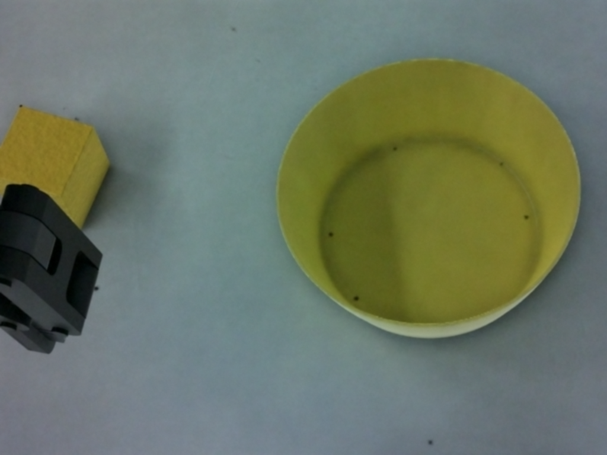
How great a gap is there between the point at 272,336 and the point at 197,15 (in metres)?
0.163

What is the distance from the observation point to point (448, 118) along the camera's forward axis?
2.068 ft

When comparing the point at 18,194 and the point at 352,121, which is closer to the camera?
the point at 18,194

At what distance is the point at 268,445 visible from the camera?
0.593 metres

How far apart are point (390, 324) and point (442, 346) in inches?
2.00

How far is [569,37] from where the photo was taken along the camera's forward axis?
65.9 cm

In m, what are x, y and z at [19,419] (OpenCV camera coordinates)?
(-0.116, 0.078, 0.608)

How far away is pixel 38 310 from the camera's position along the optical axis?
1.329 feet

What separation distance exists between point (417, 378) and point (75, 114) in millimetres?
197

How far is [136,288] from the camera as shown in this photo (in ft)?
2.059

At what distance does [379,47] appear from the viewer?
66.6cm

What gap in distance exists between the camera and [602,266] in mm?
611

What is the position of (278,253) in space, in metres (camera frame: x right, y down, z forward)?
(-0.011, 0.011, 0.628)

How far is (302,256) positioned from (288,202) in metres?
0.024

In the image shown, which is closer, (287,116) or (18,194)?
(18,194)

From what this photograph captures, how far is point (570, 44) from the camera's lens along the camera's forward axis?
2.156 feet

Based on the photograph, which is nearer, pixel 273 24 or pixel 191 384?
pixel 191 384
